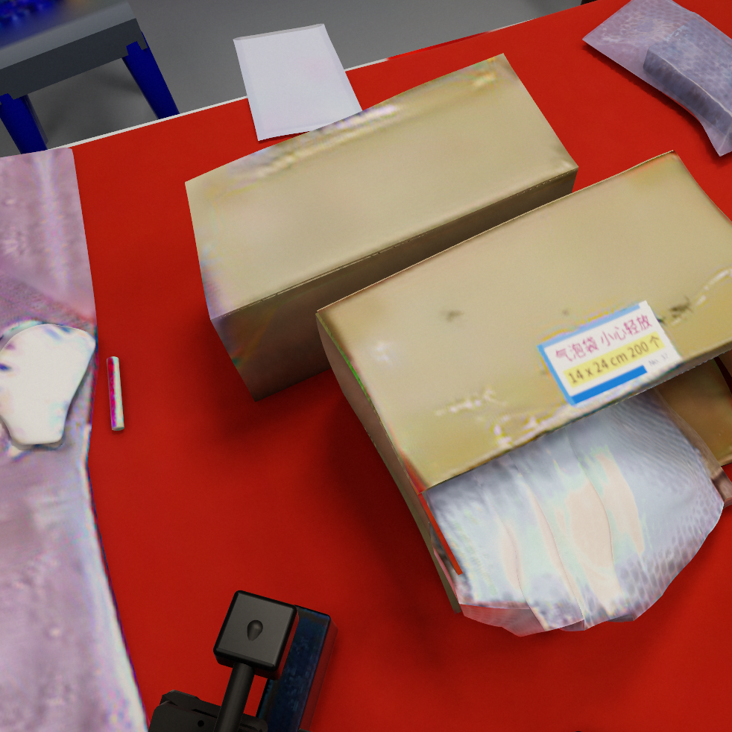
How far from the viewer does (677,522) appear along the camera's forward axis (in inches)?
25.83

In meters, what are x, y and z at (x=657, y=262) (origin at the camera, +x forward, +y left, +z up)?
(0.642, -0.227, 0.081)

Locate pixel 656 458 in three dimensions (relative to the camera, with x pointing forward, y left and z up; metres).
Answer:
(0.669, -0.234, -0.074)

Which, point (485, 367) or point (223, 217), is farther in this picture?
point (223, 217)

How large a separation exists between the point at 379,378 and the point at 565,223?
0.20 metres

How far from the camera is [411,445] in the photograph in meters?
0.59

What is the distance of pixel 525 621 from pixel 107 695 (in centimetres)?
35.6

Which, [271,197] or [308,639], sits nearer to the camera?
[308,639]

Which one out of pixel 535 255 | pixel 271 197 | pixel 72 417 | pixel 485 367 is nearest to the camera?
pixel 485 367

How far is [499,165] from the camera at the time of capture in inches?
27.34

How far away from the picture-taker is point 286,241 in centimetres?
67.5

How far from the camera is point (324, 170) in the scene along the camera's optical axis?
27.72 inches

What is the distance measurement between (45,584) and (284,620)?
32.9 cm

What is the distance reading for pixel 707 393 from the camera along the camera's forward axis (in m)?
0.77

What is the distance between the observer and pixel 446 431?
59.4 cm

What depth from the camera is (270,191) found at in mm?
695

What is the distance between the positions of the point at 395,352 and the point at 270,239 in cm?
14.9
